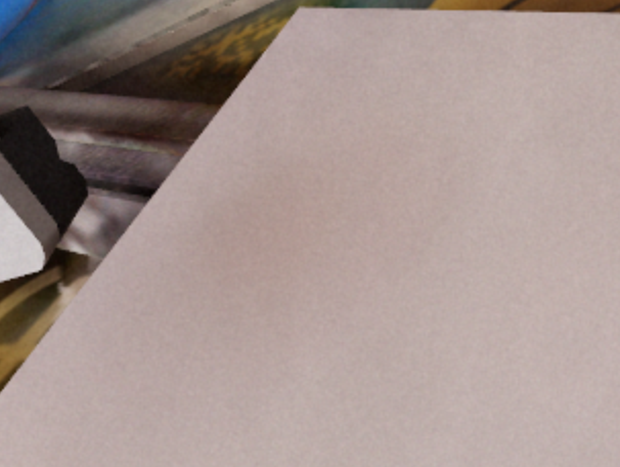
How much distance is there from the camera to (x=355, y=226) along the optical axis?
42.4cm

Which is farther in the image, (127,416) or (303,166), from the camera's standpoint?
(303,166)

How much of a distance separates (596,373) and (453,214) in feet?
0.260

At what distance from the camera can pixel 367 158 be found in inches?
17.47

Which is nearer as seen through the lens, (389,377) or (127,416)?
(389,377)

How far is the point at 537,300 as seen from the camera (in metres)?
0.368

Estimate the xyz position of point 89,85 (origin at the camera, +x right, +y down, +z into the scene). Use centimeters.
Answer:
(-10.8, -7.2, 70.2)

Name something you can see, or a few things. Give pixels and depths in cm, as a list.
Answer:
- long tile (246, 449): 38.4 cm

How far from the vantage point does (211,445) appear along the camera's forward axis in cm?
39.2

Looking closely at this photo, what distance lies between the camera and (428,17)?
1.574ft

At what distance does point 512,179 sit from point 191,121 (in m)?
0.171

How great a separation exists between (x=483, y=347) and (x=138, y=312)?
128mm

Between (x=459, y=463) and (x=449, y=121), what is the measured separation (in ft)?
0.415

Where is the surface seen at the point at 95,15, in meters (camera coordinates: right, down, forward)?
(-0.115, -0.116, 0.769)

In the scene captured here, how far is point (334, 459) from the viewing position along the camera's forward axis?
14.39 inches

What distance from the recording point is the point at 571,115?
409mm

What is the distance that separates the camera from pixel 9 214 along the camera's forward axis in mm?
192
